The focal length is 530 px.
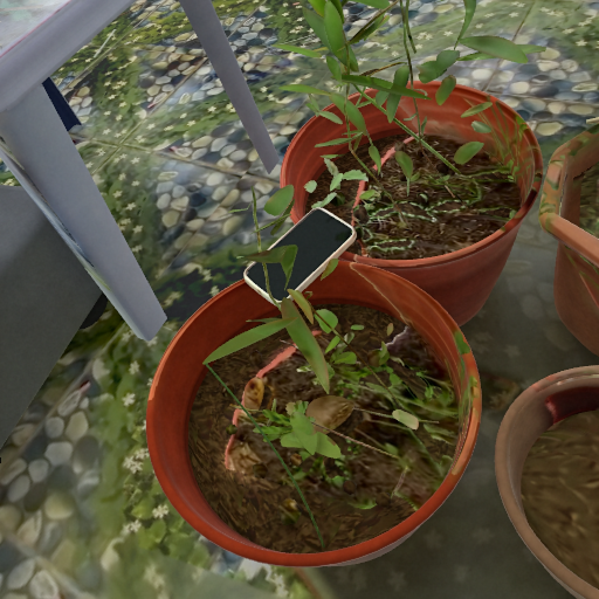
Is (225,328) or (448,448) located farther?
(225,328)

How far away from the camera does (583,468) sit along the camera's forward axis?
0.594 meters

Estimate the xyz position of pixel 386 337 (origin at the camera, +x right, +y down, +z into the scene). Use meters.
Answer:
(0.107, 0.046, 0.653)

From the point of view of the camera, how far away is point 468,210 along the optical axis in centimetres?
75.3

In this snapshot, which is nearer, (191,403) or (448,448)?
(448,448)

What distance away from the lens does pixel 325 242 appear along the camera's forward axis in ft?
2.139

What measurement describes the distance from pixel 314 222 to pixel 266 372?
19.6cm

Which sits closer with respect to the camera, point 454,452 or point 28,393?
point 454,452

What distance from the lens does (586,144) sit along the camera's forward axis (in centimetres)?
65.9

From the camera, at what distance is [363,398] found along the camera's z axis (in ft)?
1.993

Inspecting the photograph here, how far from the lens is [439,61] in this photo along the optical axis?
61.5 cm

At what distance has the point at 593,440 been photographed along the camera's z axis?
610 millimetres

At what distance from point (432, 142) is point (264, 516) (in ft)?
1.991

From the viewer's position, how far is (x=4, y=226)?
83.0cm

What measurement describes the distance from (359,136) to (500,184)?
28.3 centimetres

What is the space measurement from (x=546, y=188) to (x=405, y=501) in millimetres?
393

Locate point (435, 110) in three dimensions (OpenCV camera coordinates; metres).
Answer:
(0.210, -0.292, 0.825)
